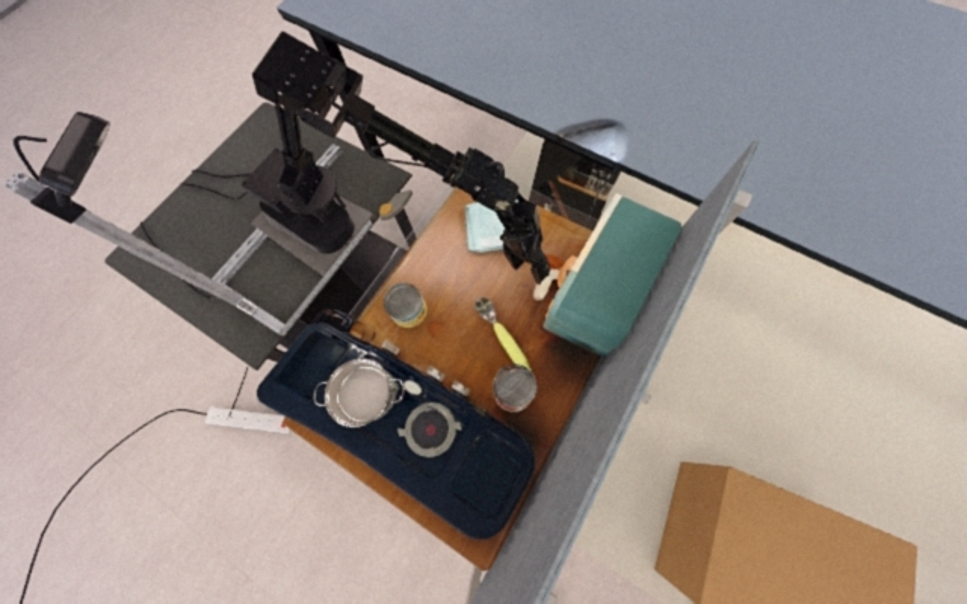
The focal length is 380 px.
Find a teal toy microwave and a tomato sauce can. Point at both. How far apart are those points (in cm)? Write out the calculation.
Teal toy microwave: at (602, 316), depth ~ 53.6 cm
Tomato sauce can: at (515, 390), depth ~ 57.3 cm
Offset in the image plane ~ 16.2 cm
Depth offset = 57.3 - 53.6 = 3.7 cm
Distance = sqrt(offset in the image plane**2 + depth offset**2) = sqrt(16.2**2 + 3.7**2) = 16.6 cm
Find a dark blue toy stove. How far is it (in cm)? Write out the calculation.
Position in the image: (441, 440)
Opposite edges: (290, 347), (520, 497)
Size in pixels = sqrt((520 - 290)**2 + (497 - 347)**2) = 275 px
Physical size ~ 44.1 cm
Distance = focal length * physical size / size in pixels = 380 * 44.1 / 275 = 60.9 cm
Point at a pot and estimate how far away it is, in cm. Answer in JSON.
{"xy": [348, 402], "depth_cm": 60.2}
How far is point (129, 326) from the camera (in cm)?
146.5
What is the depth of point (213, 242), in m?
0.825
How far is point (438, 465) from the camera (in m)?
0.576
